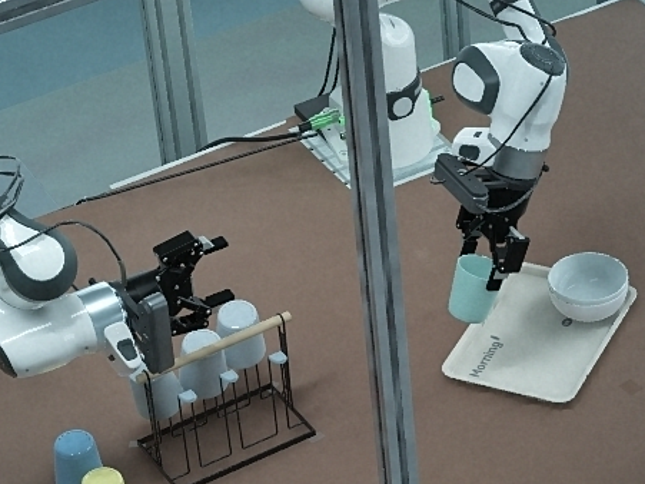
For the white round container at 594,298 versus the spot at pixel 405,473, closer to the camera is the spot at pixel 405,473.
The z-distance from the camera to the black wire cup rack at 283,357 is 4.10 m.
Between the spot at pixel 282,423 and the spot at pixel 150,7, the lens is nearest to the spot at pixel 282,423.
